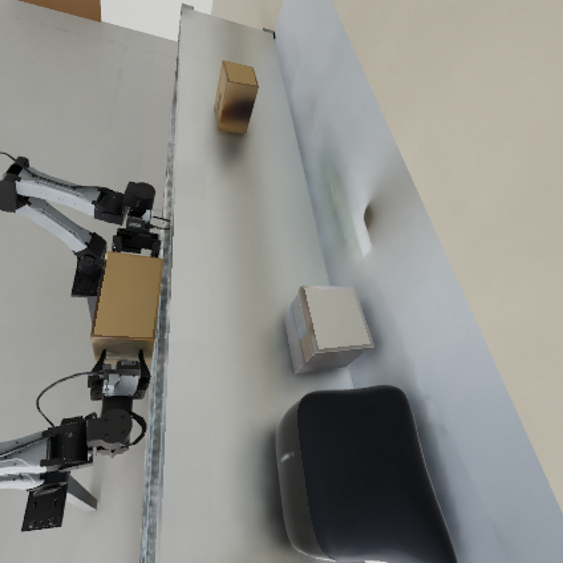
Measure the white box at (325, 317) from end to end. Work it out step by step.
True span ≈ 17.1 cm
Opposite edges: (320, 285), (335, 367)
Span in pixels = √((335 - 320)² + (367 - 285)²) = 83 px
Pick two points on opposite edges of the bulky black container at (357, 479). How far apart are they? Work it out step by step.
True span ≈ 21.9 cm
Opposite edges: (280, 488), (427, 472)
Span in pixels = √((427 - 280)² + (488 - 472)²) = 148 px
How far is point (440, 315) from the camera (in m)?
0.574
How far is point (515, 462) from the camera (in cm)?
44.2
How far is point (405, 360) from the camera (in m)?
0.643
